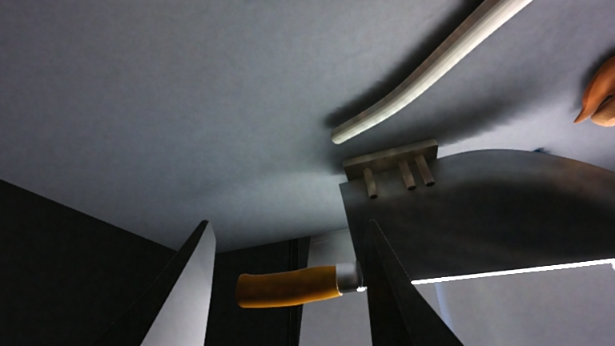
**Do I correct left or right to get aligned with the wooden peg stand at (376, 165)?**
right

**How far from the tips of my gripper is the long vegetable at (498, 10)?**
about 191 mm

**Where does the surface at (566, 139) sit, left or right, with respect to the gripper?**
right

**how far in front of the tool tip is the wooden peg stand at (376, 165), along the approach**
about 184 mm

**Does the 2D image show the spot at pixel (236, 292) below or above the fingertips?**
below

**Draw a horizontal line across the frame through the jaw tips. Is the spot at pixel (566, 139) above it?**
yes

